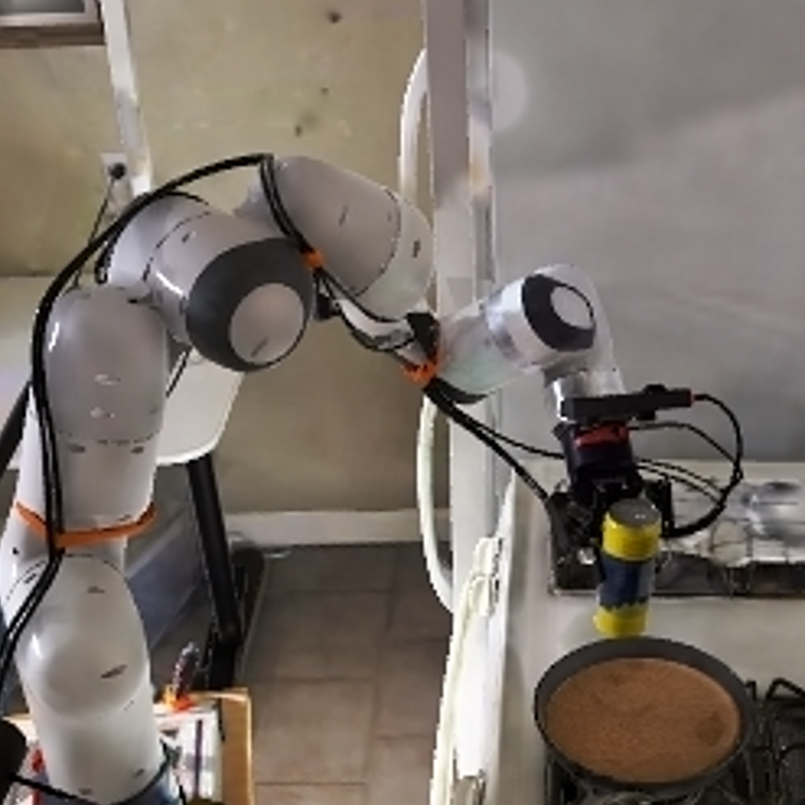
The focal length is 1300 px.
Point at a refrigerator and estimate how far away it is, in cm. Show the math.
Location: (467, 47)
Edges: (404, 96), (488, 100)
Size in pixels = √((488 - 404)² + (100 - 96)²) = 84 px
True size ≈ 10.5 cm
Depth = focal length × true size / size in pixels = 1300 × 10.5 / 84 = 162.5 cm
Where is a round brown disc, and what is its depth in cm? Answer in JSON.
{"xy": [624, 705], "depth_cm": 124.0}
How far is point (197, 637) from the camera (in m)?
2.933
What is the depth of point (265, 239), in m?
1.042
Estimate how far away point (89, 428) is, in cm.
104.0
